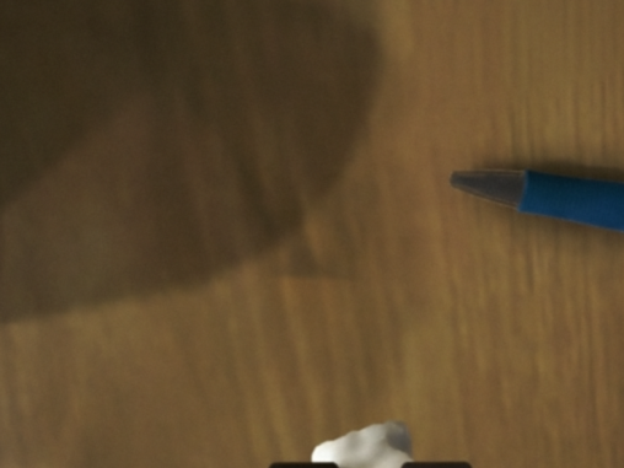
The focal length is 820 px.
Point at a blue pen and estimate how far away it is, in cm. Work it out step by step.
Position in the image: (611, 199)
Endpoints: (602, 228), (608, 180)
Size in the image = √((608 - 602)² + (228 - 180)²) = 48 px
Physical size ≈ 1.1 cm
Depth = focal length × physical size / size in the image = 820 × 1.1 / 48 = 18.8 cm
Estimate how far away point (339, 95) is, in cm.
19.6
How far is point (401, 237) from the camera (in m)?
0.20
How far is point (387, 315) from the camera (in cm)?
20.8
